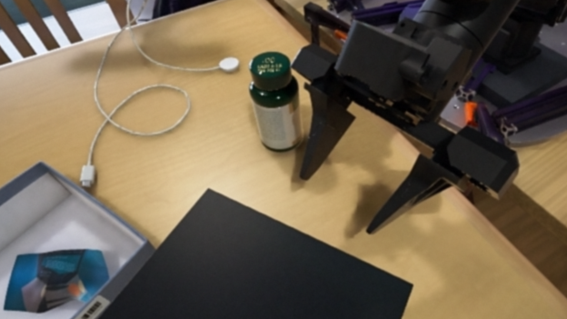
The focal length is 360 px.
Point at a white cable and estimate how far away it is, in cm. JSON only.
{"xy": [232, 65], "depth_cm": 50.5}
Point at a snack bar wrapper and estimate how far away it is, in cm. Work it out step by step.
Pixel: (50, 284)
Edges: (51, 251), (58, 307)
Apparent size = sqrt((58 - 51)^2 + (307 - 251)^2) = 56 px
True size: about 4.9 cm
Depth = focal length * true size / apparent size = 360 * 4.9 / 56 = 31.5 cm
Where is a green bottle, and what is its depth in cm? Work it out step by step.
Pixel: (286, 124)
Edges: (256, 117), (300, 111)
Apparent size = sqrt((300 - 256)^2 + (117 - 111)^2) = 44 px
True size: about 4.7 cm
Depth = focal length * true size / apparent size = 360 * 4.7 / 44 = 38.5 cm
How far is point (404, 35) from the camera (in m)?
0.25
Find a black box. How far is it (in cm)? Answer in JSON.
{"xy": [291, 301], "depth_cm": 20.0}
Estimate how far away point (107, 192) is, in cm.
38.4
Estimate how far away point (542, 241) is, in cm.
114.7
